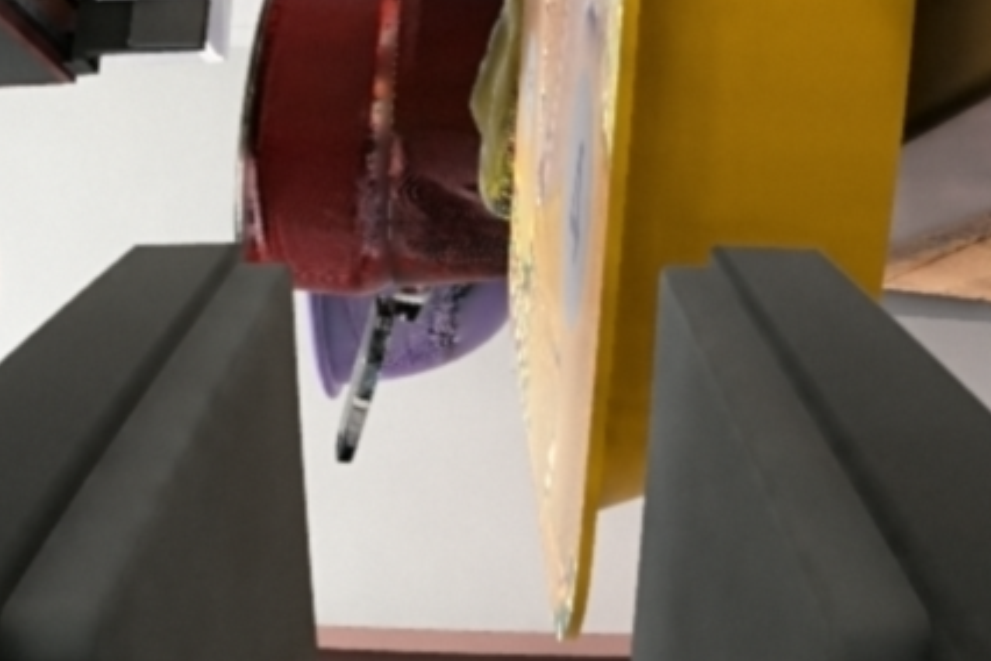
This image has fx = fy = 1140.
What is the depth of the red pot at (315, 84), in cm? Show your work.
Real size ≈ 6.8 cm
Opposite edges: (249, 58), (395, 63)
Size in pixels = √((395 − 249)² + (63 − 58)²) = 146 px
Distance = focal length × real size ÷ size in pixels = 1140 × 6.8 ÷ 146 = 53.1 cm
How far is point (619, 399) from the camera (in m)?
0.117
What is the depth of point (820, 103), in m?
0.111
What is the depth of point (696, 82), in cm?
10.7
